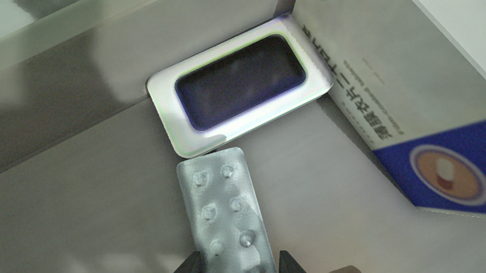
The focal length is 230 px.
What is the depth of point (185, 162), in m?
0.107
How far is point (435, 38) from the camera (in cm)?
7.5
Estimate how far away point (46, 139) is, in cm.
13.5
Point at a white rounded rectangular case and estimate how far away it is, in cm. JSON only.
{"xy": [278, 50], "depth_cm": 13.1}
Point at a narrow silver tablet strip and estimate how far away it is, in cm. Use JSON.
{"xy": [234, 220], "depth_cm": 10.4}
